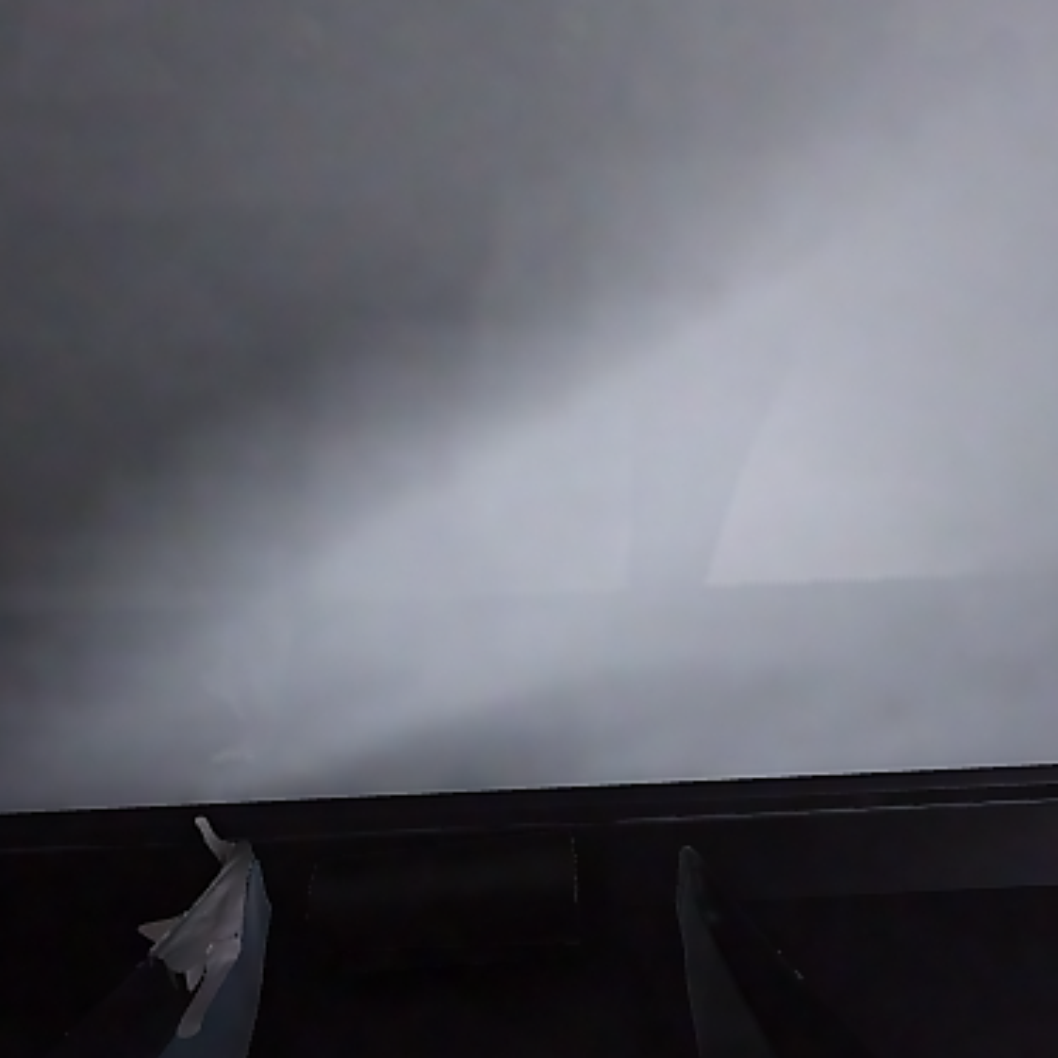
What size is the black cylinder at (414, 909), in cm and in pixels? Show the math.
Physical span ≈ 3.6 cm
Edges: (308, 921), (576, 891)
Span in the image = √((576 - 308)² + (921 - 891)²) = 270 px
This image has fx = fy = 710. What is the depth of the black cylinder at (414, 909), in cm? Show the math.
Distance from the camera = focal length × physical span / span in the image = 710 × 3.6 / 270 = 9.5 cm
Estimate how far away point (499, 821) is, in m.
0.106
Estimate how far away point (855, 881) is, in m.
0.108
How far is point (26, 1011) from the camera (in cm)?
9.6
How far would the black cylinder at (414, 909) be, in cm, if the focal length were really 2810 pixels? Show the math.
Distance from the camera = focal length × physical span / span in the image = 2810 × 3.6 / 270 = 37.5 cm
